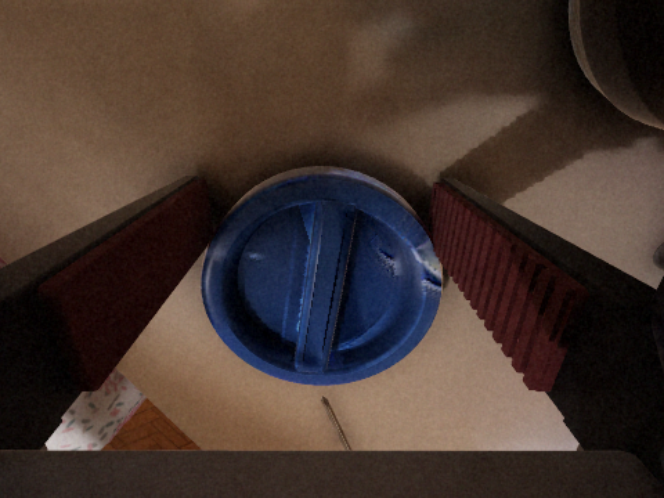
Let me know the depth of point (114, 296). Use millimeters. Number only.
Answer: 62
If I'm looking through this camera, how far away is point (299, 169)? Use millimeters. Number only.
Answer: 112
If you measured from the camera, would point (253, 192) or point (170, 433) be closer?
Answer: point (253, 192)
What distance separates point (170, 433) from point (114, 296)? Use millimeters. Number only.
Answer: 1915
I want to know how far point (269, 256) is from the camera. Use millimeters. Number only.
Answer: 122
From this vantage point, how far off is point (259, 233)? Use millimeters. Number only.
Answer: 118
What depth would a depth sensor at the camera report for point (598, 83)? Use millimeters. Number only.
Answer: 90
